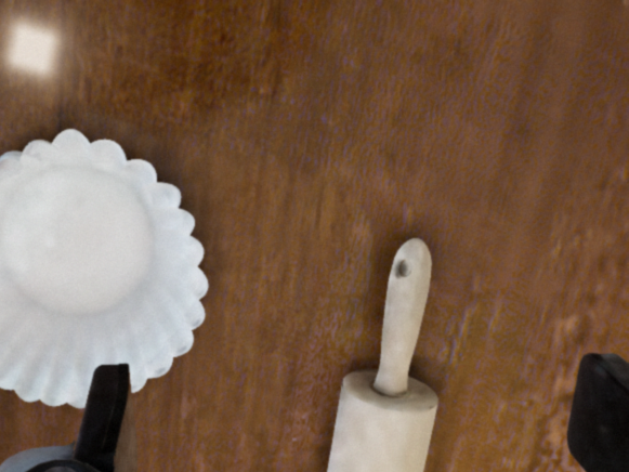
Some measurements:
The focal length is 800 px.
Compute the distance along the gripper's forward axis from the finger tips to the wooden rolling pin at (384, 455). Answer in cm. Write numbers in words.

Twenty-five centimetres.

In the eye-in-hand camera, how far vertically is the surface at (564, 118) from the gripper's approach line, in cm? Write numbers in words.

One centimetre up.

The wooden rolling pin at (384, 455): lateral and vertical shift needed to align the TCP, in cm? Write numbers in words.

Eight centimetres to the right / seventeen centimetres down.

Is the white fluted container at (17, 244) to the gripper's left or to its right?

Left.

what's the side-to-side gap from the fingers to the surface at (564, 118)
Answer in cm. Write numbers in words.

Eighteen centimetres to the right.

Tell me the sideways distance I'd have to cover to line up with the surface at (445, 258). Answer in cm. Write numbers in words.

Twelve centimetres to the right.

